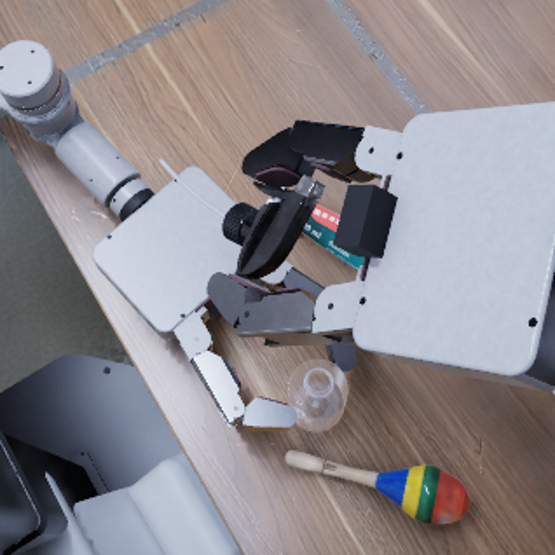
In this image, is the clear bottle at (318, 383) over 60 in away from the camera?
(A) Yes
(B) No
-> B
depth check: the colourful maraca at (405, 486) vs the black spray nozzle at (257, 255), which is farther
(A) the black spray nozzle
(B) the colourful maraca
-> B
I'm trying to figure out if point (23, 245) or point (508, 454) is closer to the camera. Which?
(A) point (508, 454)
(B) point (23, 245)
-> A
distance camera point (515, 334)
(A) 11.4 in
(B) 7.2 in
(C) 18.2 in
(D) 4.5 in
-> C
